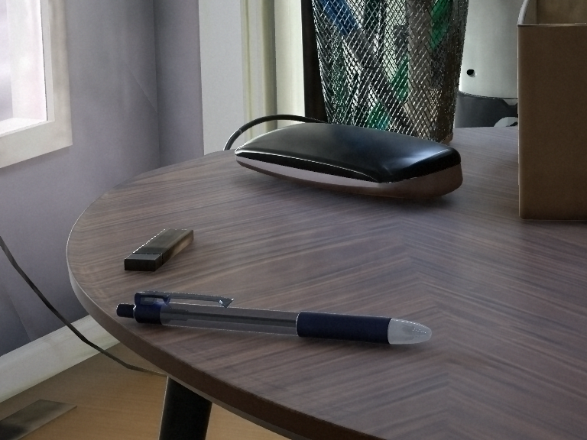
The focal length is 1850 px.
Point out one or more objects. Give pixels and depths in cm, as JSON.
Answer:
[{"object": "black glasses case", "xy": [314, 145], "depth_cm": 109.4}, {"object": "mesh container", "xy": [454, 62], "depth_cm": 122.0}, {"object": "pen", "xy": [286, 325], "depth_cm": 77.7}]

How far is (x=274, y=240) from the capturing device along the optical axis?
0.97 m

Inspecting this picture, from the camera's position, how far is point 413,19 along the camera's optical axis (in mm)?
1177

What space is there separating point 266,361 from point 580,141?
12.23 inches

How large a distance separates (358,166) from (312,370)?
329 mm

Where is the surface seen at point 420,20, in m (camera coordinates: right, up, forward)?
(0.081, 0.128, 1.186)

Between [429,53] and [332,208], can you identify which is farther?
[429,53]

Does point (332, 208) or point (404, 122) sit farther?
point (404, 122)

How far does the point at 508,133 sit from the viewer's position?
1.30 metres

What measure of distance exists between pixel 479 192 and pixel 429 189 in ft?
0.18

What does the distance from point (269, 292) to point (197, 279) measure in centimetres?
4.5

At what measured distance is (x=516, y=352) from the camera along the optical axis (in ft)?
2.47

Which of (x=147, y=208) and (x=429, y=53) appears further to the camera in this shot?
(x=429, y=53)

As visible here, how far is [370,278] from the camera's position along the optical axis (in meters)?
0.88

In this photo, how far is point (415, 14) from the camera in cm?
118.5

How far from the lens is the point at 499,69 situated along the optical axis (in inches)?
60.04

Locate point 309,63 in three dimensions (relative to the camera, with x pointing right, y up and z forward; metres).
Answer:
(0.018, 0.170, 2.007)

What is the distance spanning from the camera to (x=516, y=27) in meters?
1.51
